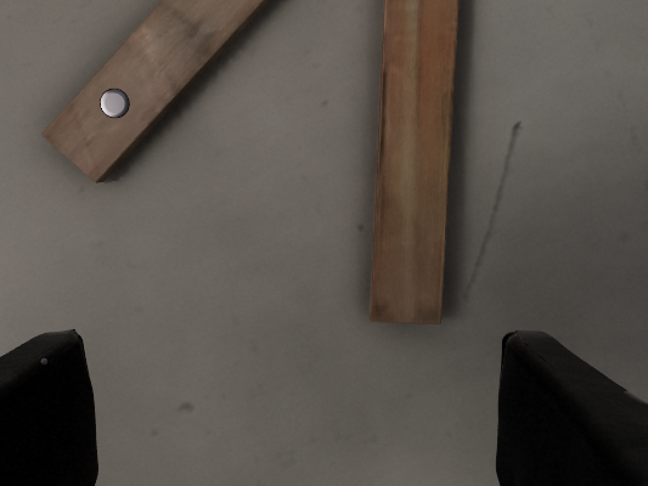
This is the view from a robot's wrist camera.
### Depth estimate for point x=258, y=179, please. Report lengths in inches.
approximately 8.2 inches

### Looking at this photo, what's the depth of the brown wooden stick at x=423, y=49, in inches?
approximately 7.8 inches

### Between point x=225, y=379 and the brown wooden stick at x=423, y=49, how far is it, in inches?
approximately 3.9 inches

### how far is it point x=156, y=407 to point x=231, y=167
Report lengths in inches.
approximately 2.6 inches

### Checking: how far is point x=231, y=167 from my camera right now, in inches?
approximately 8.2 inches

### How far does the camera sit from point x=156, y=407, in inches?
approximately 8.5 inches

